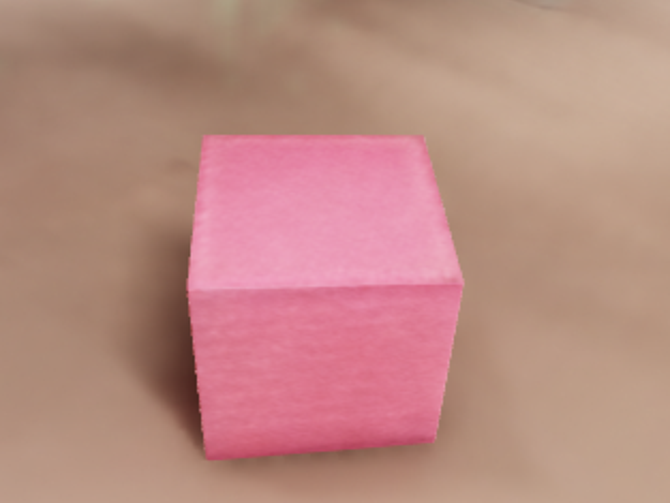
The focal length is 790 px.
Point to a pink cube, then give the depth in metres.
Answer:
(320, 249), 0.181 metres

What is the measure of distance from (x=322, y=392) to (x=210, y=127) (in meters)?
0.166

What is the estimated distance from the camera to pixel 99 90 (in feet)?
1.143

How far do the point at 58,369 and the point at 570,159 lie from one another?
0.208m

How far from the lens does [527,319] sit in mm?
250

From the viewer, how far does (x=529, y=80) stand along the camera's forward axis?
373mm

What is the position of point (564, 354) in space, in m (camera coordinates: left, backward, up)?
(-0.072, -0.239, -0.032)

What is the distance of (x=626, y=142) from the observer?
0.333m

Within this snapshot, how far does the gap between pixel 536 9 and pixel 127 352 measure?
1.028 ft

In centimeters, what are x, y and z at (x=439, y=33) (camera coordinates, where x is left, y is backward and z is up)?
(-5.7, -40.7, 11.5)

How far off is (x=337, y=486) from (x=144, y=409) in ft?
0.188

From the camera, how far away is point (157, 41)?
15.14 inches

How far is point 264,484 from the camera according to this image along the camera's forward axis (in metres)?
0.206

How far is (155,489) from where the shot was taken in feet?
0.675

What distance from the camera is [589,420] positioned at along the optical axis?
22.0cm
